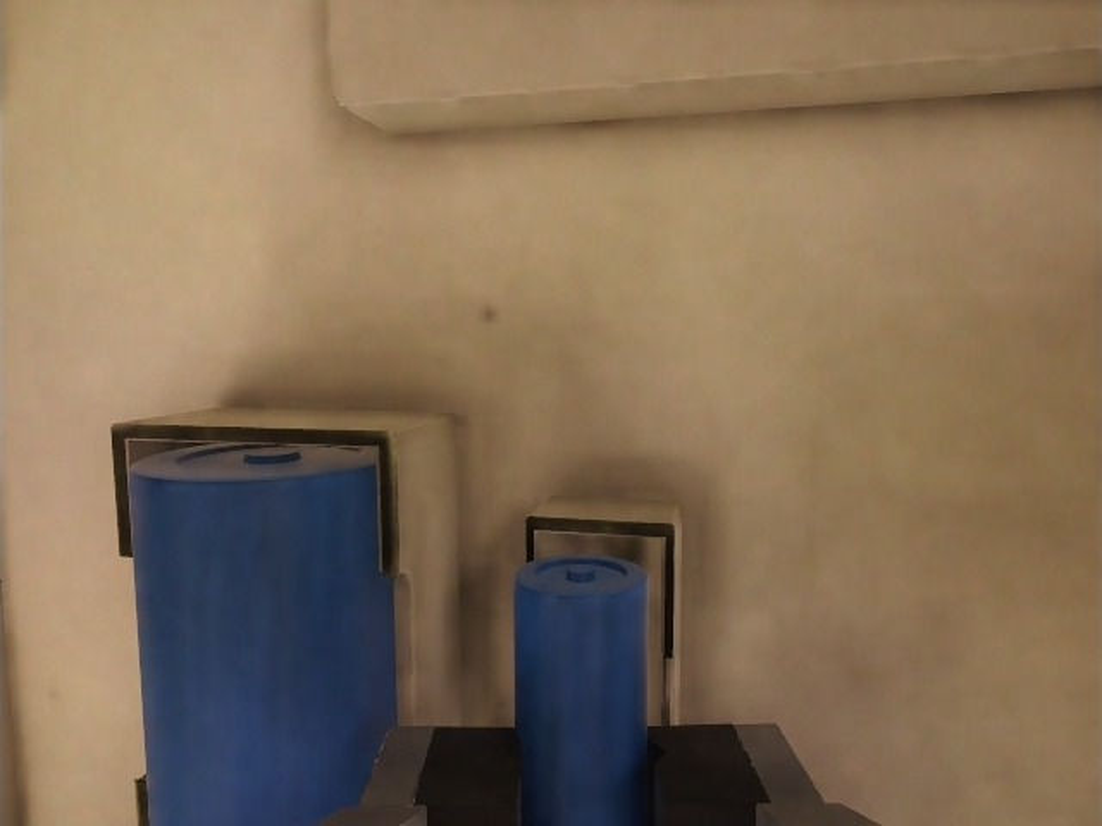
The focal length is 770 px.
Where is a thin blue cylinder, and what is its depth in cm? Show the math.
Location: (605, 740)
Endpoints: (515, 690), (646, 690)
Size in pixels = 646 - 515 = 131 px
True size ≈ 1.4 cm
Depth = focal length * true size / size in pixels = 770 * 1.4 / 131 = 8.2 cm
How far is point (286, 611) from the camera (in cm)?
8.5
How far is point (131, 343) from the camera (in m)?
0.120
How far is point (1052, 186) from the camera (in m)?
0.089
